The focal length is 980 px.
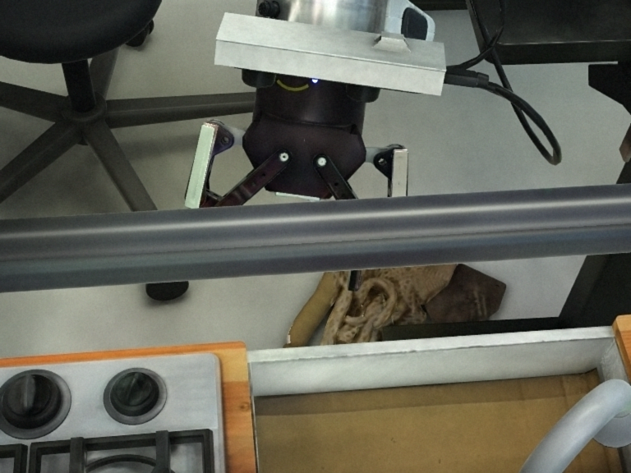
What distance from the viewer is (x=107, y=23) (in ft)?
4.253

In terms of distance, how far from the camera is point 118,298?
4.982 feet

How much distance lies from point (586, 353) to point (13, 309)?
0.939 metres

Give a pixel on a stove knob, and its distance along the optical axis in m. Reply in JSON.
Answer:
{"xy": [33, 397], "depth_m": 0.754}

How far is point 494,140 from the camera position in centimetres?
175.2

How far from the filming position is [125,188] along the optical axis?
1.514 meters

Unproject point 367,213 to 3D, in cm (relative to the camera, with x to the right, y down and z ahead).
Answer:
(1.5, -0.6, 27.6)

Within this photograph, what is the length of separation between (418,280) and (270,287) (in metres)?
0.233

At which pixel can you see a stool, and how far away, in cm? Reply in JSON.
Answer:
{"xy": [51, 30], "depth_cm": 127.8}

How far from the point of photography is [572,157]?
1.735 metres

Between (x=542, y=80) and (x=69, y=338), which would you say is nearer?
(x=69, y=338)

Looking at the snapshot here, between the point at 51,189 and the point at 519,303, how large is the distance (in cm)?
79.4

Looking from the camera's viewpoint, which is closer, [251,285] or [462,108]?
[251,285]

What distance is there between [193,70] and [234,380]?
1.115 meters

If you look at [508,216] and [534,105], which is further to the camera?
[534,105]

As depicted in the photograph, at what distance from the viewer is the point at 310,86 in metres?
0.622

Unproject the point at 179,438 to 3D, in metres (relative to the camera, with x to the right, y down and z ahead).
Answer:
(-0.105, 0.155, 0.751)

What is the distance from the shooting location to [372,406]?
0.885 metres

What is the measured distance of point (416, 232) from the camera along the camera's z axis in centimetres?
27.6
